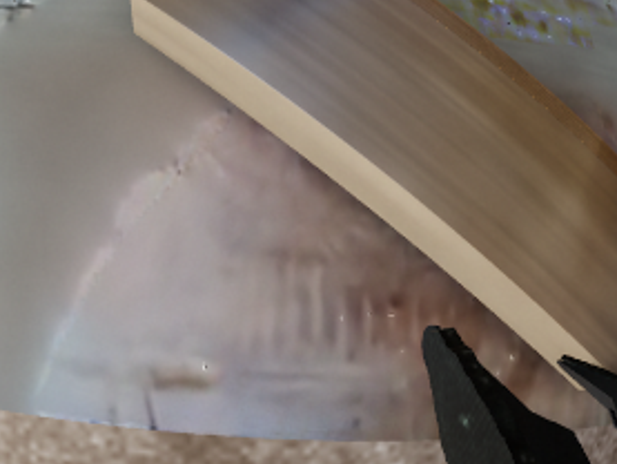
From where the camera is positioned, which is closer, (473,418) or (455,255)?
(473,418)

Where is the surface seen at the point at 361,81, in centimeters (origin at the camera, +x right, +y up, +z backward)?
(2.0, 5.2, -19.5)

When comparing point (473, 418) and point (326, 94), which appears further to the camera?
point (326, 94)

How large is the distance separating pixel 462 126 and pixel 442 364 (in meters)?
0.13

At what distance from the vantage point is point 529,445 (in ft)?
0.25

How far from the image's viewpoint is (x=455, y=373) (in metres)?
0.09

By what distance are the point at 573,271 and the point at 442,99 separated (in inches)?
3.17

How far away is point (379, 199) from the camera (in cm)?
20.5

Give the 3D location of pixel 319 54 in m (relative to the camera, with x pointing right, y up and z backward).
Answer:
(0.006, 0.062, -0.194)

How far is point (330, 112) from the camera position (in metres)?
0.19

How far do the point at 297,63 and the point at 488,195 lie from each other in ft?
0.27

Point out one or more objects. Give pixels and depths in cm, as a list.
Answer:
- light brown wood plank [464, 157]: 19.8 cm

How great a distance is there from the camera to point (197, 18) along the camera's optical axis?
187 mm

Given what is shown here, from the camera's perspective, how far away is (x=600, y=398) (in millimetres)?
198

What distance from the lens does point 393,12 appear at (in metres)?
0.21

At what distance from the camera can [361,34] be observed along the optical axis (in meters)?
0.20

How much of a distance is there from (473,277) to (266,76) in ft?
0.34
